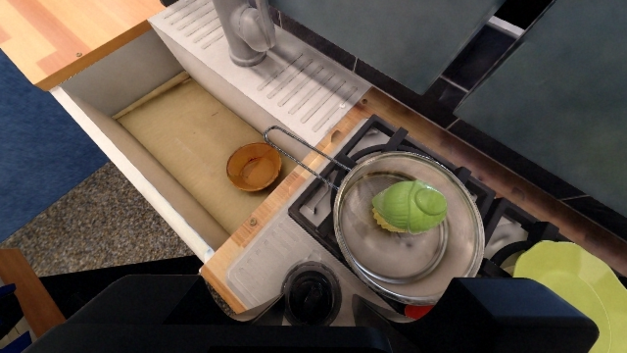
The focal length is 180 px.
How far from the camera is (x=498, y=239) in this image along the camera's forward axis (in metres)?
0.162

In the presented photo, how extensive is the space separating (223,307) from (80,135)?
0.750 meters

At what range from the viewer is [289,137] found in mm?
235

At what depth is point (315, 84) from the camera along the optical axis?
9.11 inches

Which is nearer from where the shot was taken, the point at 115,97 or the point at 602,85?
the point at 602,85

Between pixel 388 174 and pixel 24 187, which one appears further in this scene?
pixel 24 187

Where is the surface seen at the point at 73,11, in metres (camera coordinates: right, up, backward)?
(-0.356, 0.245, -0.271)

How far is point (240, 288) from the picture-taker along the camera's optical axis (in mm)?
148

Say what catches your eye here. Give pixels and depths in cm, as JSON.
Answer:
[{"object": "stove knob", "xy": [318, 294], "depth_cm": 12.9}, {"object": "orange-brown container", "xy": [246, 163], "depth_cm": 29.4}, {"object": "tap lever", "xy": [263, 37], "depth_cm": 19.2}]

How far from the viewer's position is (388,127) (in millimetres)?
187

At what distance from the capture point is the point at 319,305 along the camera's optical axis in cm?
13.3

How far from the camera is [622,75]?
0.291 ft

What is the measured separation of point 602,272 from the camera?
5.14 inches

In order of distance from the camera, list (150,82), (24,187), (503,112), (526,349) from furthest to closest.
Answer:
1. (24,187)
2. (150,82)
3. (503,112)
4. (526,349)

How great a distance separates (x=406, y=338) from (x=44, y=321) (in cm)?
29.4

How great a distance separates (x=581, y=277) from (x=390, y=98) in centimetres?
21.6

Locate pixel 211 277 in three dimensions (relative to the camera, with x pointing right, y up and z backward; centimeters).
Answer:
(-9.0, -9.0, -16.1)

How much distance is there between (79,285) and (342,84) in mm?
421
